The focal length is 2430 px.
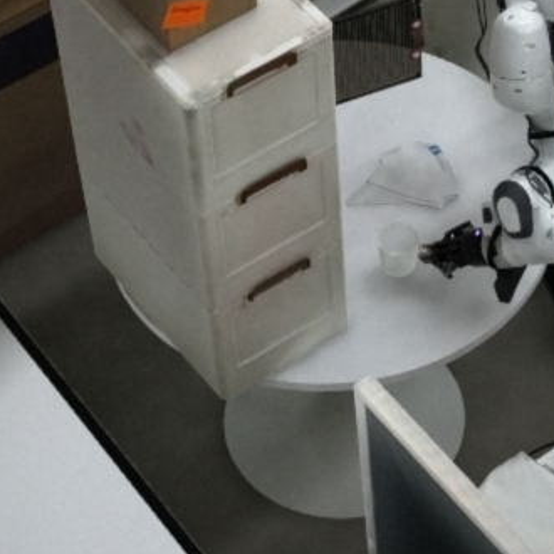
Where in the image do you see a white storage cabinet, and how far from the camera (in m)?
(214, 148), 4.081 m

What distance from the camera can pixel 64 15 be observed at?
426.7cm

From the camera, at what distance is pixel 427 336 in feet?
15.30

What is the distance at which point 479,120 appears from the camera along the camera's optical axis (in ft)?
16.44

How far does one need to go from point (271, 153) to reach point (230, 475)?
4.521ft

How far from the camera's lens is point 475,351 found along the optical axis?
5.57m

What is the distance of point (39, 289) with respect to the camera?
5.76 m

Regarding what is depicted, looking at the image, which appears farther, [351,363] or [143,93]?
[351,363]

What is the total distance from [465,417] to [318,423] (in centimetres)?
33.9

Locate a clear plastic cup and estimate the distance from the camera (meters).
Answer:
[398, 242], 4.747 meters

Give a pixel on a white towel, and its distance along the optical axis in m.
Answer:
(415, 167), 4.864 m

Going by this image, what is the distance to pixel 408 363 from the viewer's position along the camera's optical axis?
15.174 ft

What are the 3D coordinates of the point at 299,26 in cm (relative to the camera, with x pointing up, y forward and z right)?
(42.0, 406.3, 3.8)

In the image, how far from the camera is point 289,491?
5.34m

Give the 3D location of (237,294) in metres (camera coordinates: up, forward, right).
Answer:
(-0.032, 4.391, -0.071)

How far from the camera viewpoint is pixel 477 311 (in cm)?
469.4

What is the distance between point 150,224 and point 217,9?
0.55 metres

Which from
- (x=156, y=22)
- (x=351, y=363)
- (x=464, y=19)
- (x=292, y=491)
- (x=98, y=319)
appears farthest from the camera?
(x=464, y=19)

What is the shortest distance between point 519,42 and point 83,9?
0.77 metres

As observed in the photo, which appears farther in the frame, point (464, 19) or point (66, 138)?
point (464, 19)
